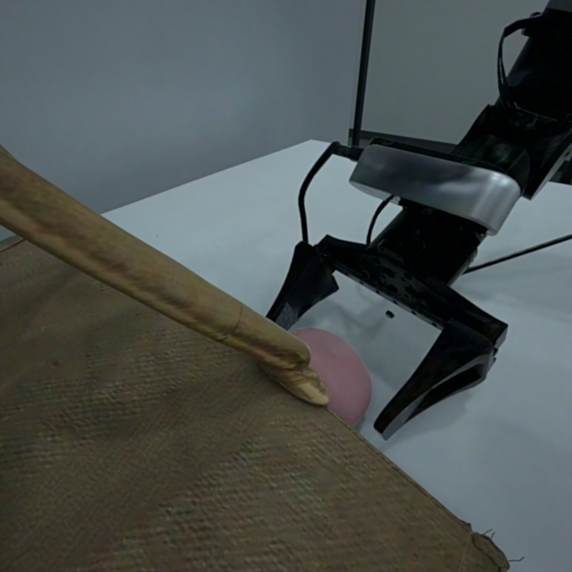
[INFO] further back: pixel (206, 469) or pixel (338, 397): pixel (338, 397)
[INFO] pixel (215, 316) depth value: 11.4 centimeters
[INFO] measured depth of pixel (148, 398): 15.5 centimeters
[INFO] pixel (482, 208) observed depth: 16.0 centimeters
[INFO] nearer to lens (pixel (203, 514) / pixel (462, 357)): pixel (203, 514)
[INFO] distance pixel (338, 397) to pixel (462, 357): 6.9 centimeters
[INFO] 3D distance between pixel (206, 469) and pixel (203, 514): 1.5 centimeters
[INFO] real distance pixel (482, 208) to pixel (148, 398): 17.2 centimeters
